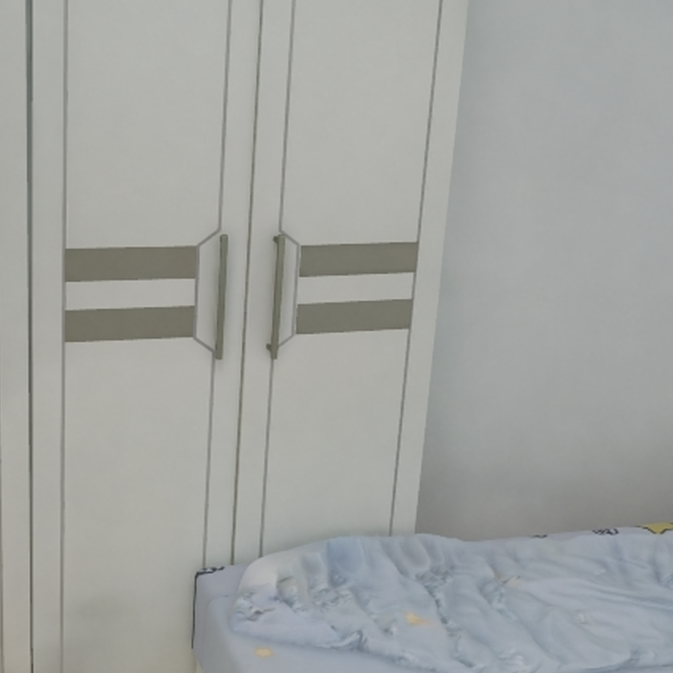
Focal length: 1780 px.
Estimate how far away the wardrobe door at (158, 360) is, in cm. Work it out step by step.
Real size ≈ 39.1 cm
Edge pixels: (31, 360), (240, 360)
Apparent size = 240 - 31 = 209 px
Depth = focal length · real size / apparent size = 1780 · 39.1 / 209 = 333.0 cm
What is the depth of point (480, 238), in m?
4.098
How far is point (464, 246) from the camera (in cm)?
409.0
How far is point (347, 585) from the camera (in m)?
3.520
